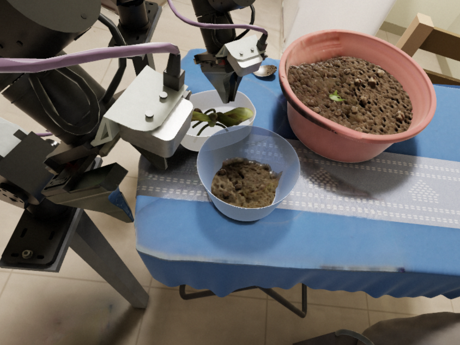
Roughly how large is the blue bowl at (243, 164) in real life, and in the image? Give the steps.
Physical span: about 17.3 cm
Edges: (212, 134), (280, 202)
Span in pixels = sqrt((280 - 212)^2 + (202 - 134)^2) = 96 px
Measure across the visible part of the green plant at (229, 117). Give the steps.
Physical span: about 11.7 cm
Edges: (196, 123), (253, 114)
Span in pixels = sqrt((253 - 196)^2 + (123 - 114)^2) = 58 px
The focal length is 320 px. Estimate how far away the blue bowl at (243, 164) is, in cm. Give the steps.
Distance = focal length * physical span / span in pixels = 320 * 17.3 / 96 = 57.7 cm
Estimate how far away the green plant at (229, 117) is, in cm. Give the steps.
Distance = focal length * physical span / span in pixels = 320 * 11.7 / 58 = 64.6 cm
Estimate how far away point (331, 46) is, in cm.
73.2
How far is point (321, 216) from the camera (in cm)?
60.5
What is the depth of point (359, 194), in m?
0.643
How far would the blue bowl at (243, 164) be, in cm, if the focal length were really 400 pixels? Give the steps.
Distance = focal length * physical span / span in pixels = 400 * 17.3 / 96 = 72.1 cm
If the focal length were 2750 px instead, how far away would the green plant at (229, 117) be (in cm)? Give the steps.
Distance = focal length * physical span / span in pixels = 2750 * 11.7 / 58 = 554.7 cm
